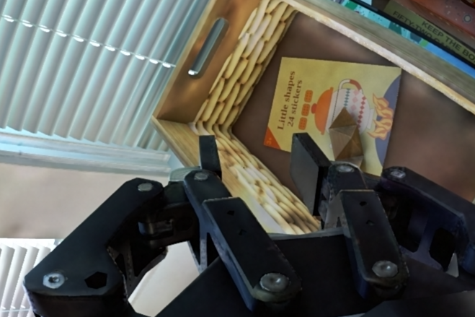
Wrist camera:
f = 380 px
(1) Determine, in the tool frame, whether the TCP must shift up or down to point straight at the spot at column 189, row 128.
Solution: down
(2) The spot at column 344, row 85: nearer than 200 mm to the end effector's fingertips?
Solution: no
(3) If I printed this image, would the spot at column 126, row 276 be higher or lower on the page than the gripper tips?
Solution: lower
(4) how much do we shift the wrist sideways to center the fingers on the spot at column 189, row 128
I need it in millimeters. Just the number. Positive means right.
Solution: -27
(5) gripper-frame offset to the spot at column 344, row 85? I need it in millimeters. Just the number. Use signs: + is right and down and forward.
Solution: (129, 17, 196)
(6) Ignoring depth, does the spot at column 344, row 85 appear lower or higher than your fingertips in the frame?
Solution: higher
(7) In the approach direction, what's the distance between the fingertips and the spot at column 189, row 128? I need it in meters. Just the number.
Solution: 0.24
